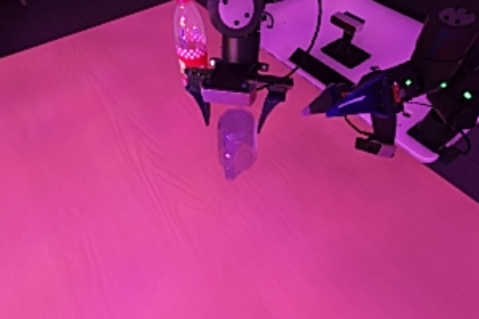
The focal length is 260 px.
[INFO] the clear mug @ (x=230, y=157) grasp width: 71 millimetres
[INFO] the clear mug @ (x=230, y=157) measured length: 126 millimetres
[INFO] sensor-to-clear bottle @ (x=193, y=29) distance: 493 millimetres
